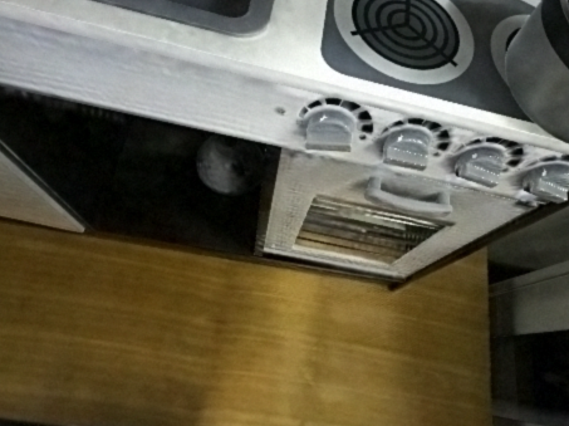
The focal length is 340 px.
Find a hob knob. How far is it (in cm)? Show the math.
Location: (410, 152)
Opposite edges: (383, 147), (428, 151)
Apparent size = √((428 - 383)² + (151 - 147)²) = 45 px
Real size ≈ 3.8 cm
Depth = focal length · real size / apparent size = 340 · 3.8 / 45 = 28.7 cm
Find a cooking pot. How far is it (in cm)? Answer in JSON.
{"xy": [550, 67], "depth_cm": 22.5}
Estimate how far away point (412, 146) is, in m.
0.288
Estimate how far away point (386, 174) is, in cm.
35.9
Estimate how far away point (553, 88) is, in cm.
23.0
